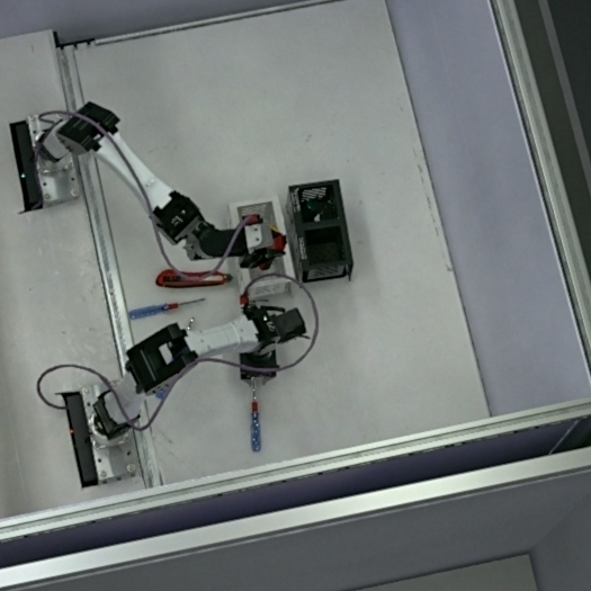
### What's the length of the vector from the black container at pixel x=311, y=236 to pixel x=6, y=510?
0.85 m.

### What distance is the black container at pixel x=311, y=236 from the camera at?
4.24 m.

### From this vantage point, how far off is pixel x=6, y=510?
4.13 m.

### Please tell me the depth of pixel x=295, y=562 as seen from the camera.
3.55 m.

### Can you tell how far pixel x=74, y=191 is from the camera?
4.29 m.

